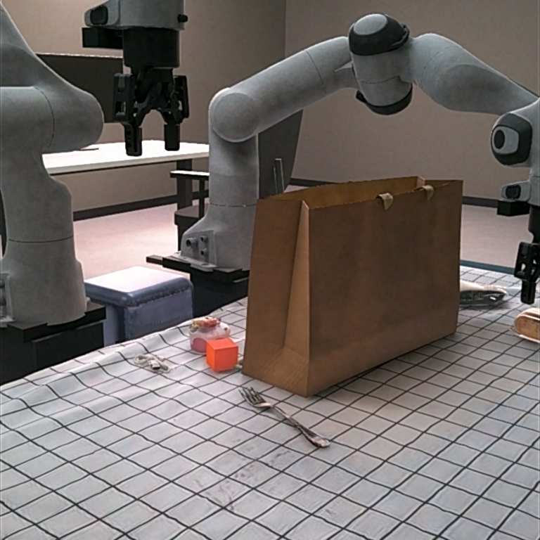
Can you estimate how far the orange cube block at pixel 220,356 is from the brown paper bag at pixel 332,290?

~8.3 inches

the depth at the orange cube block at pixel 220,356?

~43.1 inches

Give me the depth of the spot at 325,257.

~38.4 inches

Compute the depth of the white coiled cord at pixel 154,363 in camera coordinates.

~43.4 inches

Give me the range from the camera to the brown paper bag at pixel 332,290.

~39.4 inches

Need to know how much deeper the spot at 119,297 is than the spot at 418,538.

~28.2 inches

